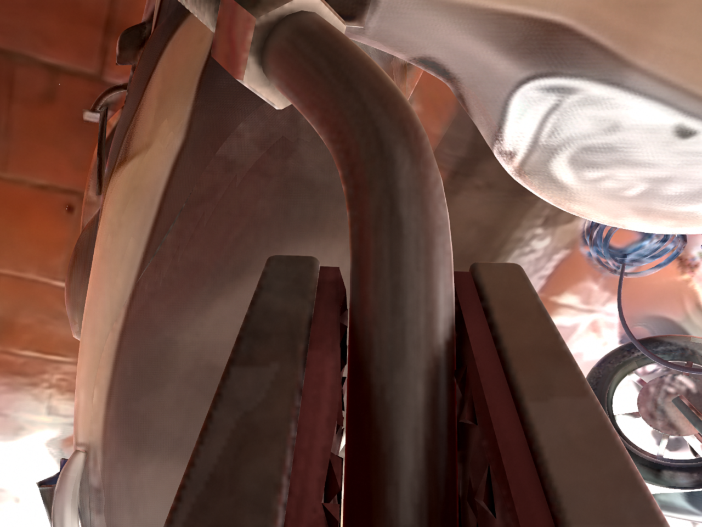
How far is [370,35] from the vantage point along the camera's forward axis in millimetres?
266

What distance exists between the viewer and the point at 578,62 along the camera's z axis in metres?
0.260

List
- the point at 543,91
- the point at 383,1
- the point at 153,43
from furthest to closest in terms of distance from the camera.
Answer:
the point at 153,43
the point at 543,91
the point at 383,1

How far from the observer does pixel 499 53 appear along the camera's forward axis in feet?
0.883

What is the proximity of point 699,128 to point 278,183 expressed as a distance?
1.582ft

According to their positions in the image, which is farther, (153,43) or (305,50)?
(153,43)

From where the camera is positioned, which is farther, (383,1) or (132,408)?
(132,408)

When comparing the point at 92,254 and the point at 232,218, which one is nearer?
the point at 232,218

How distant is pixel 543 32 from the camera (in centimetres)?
25.5

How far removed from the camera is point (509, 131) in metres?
0.308

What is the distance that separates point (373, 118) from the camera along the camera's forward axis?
64 mm

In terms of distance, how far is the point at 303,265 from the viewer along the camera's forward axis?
0.069 m

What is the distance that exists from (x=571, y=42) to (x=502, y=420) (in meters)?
0.238

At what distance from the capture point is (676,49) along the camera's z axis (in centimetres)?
24.9

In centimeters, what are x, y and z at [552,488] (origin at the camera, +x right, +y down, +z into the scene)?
(1.2, 1.3, 4.1)

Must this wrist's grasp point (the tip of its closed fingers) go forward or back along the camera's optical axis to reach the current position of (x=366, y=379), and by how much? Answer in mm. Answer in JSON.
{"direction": "back", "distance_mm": 18}

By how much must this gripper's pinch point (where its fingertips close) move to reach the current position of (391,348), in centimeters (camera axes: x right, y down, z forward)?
(-0.1, -0.1, -1.8)

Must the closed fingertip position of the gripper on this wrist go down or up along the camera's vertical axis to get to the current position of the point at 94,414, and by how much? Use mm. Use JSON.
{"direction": "down", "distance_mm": 191}

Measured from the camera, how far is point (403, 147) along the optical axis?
63mm

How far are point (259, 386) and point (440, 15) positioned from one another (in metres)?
0.228

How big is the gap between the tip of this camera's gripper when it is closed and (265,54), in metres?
0.034

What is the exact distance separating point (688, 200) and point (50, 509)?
0.960 m

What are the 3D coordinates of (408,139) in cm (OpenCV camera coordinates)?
(0.5, -1.1, 6.4)

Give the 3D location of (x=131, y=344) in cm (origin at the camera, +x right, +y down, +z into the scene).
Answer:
(-26.8, 9.9, 84.9)

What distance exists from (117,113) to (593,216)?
924 millimetres

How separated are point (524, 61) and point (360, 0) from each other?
0.233ft

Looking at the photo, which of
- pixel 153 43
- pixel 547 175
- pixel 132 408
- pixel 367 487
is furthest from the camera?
pixel 153 43
